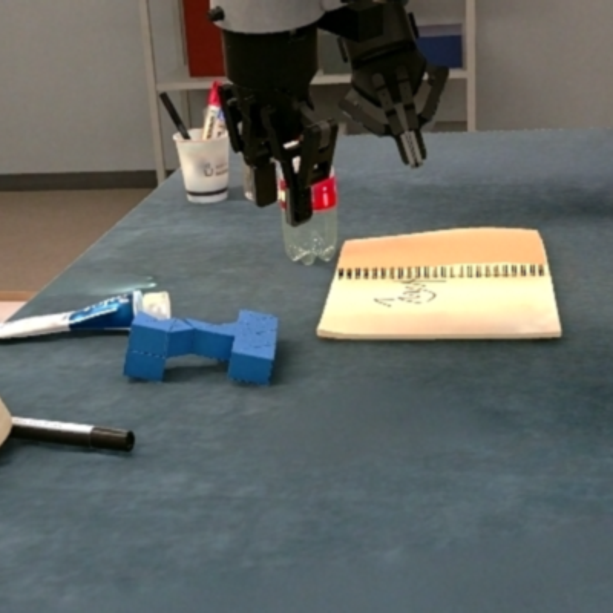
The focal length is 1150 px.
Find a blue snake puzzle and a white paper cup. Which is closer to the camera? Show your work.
Blue snake puzzle: pixel (255, 344), depth ≈ 92.7 cm
White paper cup: pixel (199, 180), depth ≈ 143.8 cm
Depths: 92.7 < 143.8
Closer: blue snake puzzle
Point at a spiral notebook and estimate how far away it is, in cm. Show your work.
Location: (393, 284)
Opposite edges: (332, 283), (551, 283)
Size in pixels = 551 − 332 = 219 px
Real size ≈ 20.5 cm
Depth = focal length × real size / size in pixels = 1150 × 20.5 / 219 = 107.6 cm
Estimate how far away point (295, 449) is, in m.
0.807
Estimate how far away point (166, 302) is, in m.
1.043
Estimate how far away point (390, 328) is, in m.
0.992
